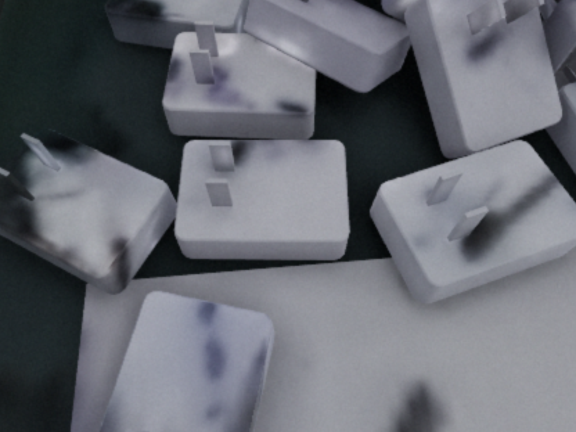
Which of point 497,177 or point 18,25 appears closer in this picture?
point 497,177

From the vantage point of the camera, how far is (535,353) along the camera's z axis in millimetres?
129

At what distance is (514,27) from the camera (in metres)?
0.15

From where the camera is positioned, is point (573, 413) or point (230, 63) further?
point (230, 63)

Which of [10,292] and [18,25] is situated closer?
[10,292]

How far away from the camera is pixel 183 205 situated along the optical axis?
0.14 m

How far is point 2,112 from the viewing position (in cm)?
17.1

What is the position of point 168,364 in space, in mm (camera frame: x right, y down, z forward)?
(-32, 39, 112)

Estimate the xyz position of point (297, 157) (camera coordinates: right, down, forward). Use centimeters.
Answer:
(0.3, -1.9, 14.5)

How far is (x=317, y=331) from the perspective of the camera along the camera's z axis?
13.1 centimetres

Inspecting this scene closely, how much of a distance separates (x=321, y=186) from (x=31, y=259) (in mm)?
99

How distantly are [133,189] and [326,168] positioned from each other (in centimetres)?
6.1

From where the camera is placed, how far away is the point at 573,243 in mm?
134

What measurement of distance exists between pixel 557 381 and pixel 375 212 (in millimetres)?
70

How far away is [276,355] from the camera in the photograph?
0.13m

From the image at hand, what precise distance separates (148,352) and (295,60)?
0.367 ft

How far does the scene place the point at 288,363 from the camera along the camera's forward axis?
12.7 centimetres
